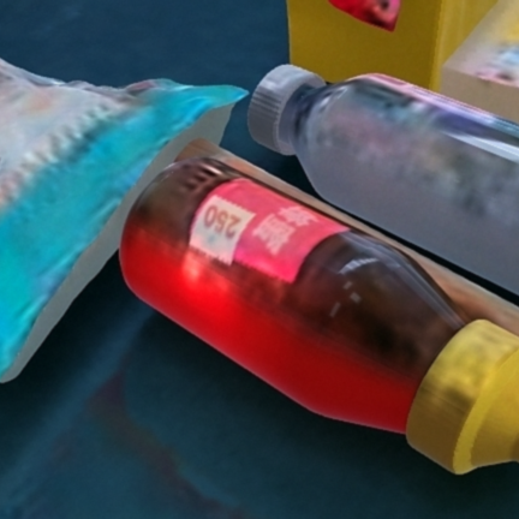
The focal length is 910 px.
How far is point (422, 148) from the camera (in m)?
0.31
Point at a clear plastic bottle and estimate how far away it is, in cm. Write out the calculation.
Position in the image: (507, 191)
Edge pixels: (435, 253), (502, 116)
Size in the image = √((502 - 435)² + (253 - 116)²) = 153 px
True size ≈ 5.1 cm
Distance from the camera = focal length · true size / size in the image = 910 · 5.1 / 153 = 30.3 cm
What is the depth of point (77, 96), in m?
0.37
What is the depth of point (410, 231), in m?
0.32
